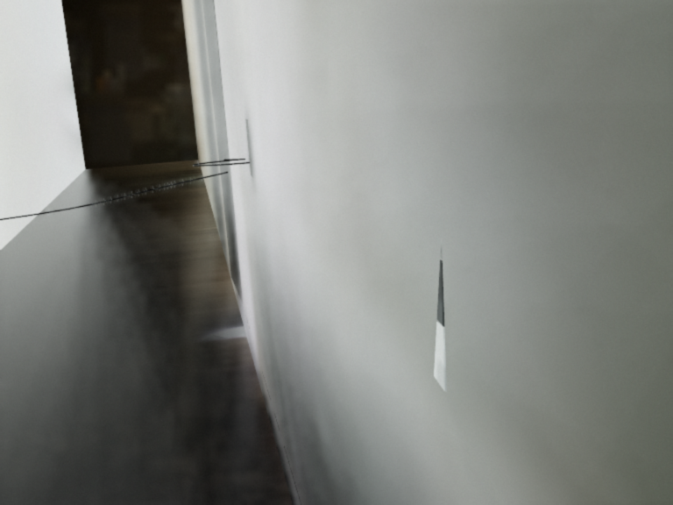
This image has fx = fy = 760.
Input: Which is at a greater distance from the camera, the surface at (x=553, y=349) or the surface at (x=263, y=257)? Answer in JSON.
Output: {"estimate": "surface at (x=263, y=257)"}
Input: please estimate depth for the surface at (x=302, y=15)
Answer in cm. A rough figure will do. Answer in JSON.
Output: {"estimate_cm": 72}
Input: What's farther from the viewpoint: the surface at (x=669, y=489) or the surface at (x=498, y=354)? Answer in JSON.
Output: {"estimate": "surface at (x=498, y=354)"}
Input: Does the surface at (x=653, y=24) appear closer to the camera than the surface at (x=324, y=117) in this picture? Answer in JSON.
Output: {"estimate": true}
